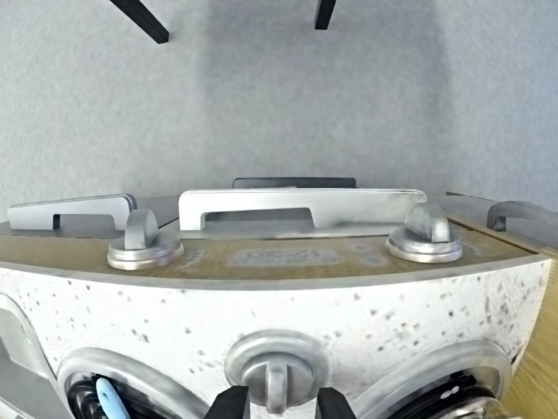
Q: How far forward until the jaws are level with the panel knob at (147,241) (inches)? A rough figure will do.
A: It's 2 inches.
Q: How far forward until the jaws are level with pixel (397,198) (inches)? A rough figure will do.
A: It's 6 inches.
Q: Estimate the distance from the fingertips to pixel (514,276). Give it in inches. A rough figure will do.
A: About 6 inches straight-line.
Q: Shift needed to aim at the panel knob at (147,241), excluding any forward motion (inches)? A rough figure will do.
A: You'd go 3 inches to the left and 2 inches up.
Q: For alignment with pixel (397,198), what lateral step should the arm take (inches)? A rough figure will do.
A: 4 inches to the right or so.
Q: Would the jaws have to travel up or down in the wrist-cam image to be aimed directly at pixel (397,198)?
A: Camera frame says up.
